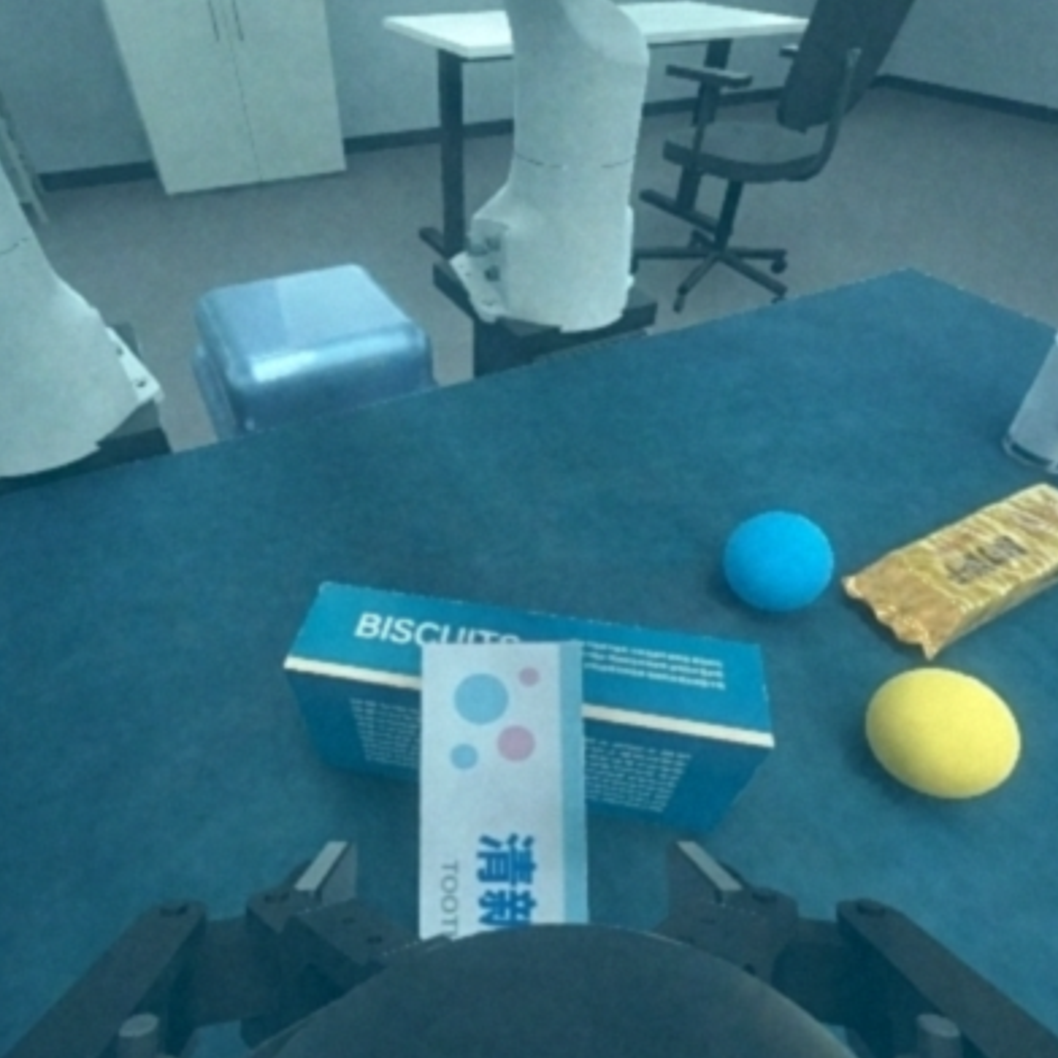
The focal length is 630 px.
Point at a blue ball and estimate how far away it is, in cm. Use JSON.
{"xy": [772, 564], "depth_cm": 37.0}
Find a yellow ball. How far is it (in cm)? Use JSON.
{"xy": [918, 718], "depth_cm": 29.7}
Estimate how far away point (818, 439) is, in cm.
53.8
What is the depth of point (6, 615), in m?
0.400
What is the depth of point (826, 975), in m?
0.120
